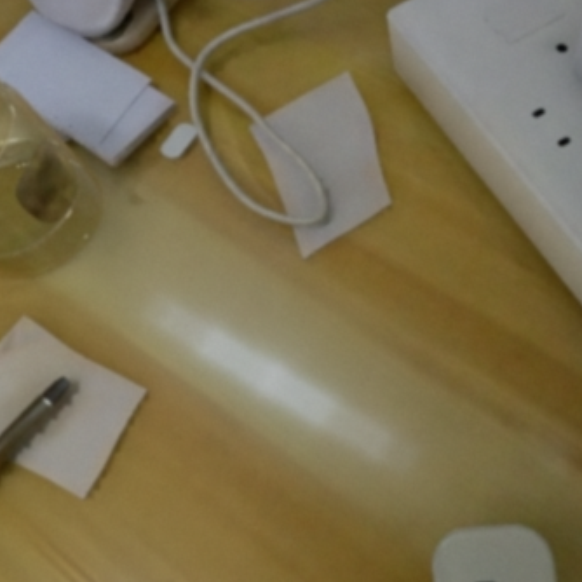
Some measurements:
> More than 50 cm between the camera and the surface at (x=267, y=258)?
No.
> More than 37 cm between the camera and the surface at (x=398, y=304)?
No.
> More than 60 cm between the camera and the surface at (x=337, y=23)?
No.
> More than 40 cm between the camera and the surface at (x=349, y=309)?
No.
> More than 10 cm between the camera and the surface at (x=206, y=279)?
Yes.
